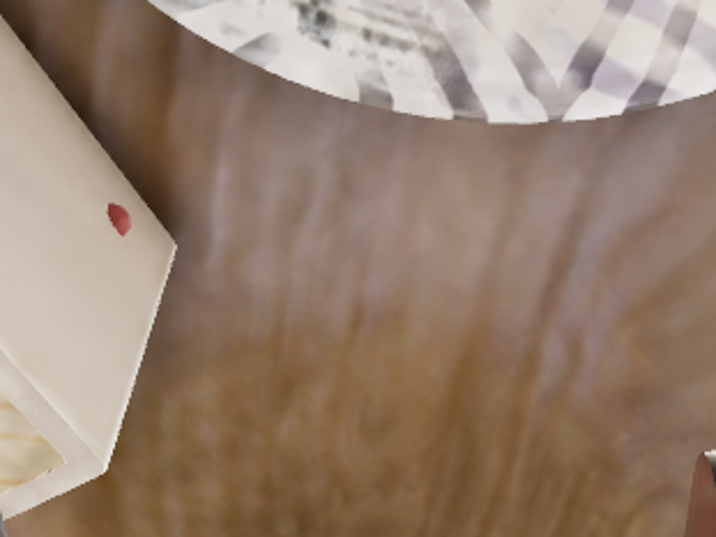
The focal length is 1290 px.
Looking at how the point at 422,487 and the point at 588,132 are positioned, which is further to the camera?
the point at 422,487

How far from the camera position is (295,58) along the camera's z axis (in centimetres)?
17.1

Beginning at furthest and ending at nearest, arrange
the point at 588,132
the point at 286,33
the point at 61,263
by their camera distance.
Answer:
the point at 588,132
the point at 61,263
the point at 286,33

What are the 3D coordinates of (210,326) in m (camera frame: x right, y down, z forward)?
(-0.027, 0.011, 0.243)

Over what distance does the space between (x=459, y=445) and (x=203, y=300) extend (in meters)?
0.06

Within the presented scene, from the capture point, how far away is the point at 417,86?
17.3 centimetres

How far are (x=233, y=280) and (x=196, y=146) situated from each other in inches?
1.07

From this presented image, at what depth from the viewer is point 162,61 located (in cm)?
21.6

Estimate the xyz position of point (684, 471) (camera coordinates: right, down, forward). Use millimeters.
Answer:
(66, 41, 257)

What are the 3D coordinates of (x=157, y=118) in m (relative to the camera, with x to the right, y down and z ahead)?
(-0.034, -0.025, 0.221)

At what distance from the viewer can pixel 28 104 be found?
0.21 meters

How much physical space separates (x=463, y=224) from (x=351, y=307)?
0.03 m

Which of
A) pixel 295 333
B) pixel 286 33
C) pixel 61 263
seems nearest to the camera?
pixel 286 33

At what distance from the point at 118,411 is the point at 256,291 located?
55 mm

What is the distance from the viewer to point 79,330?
0.620 feet

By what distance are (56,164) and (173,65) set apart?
0.087 ft

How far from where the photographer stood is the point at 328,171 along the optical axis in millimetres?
225

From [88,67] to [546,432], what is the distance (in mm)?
111

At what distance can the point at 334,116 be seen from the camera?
0.722ft

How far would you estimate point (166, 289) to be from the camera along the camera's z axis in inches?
9.40

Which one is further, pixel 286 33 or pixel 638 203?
pixel 638 203

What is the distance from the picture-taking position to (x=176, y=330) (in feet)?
0.80

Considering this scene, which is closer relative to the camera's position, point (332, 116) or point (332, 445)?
point (332, 116)
